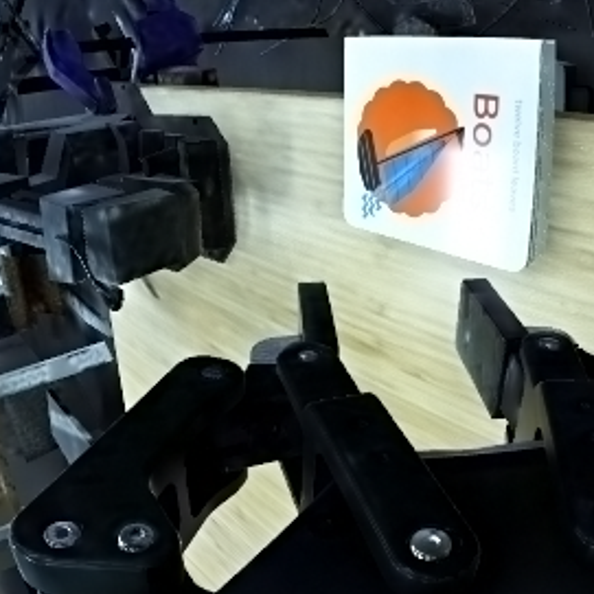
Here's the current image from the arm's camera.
(1) Distance from camera to the spot at 77,435 minus distance to the white book located at 443,163: what is it (cm)?
Solution: ~84.5 cm
(2) Which is farther away in this picture, the spot at 393,77 or the spot at 356,529?
Solution: the spot at 393,77
(3) Is the spot at 270,154 nearer than 20 cm to the camera or not?
Solution: no
(4) Report the depth value at the spot at 185,446. Use cm.
Solution: ~10.4 cm
(5) Can you tell me which is farther away, the spot at 126,27 or the spot at 312,424?
Solution: the spot at 126,27
(6) How far is the white book located at 443,163 to the spot at 356,529 (cm)?
Solution: ~19.3 cm
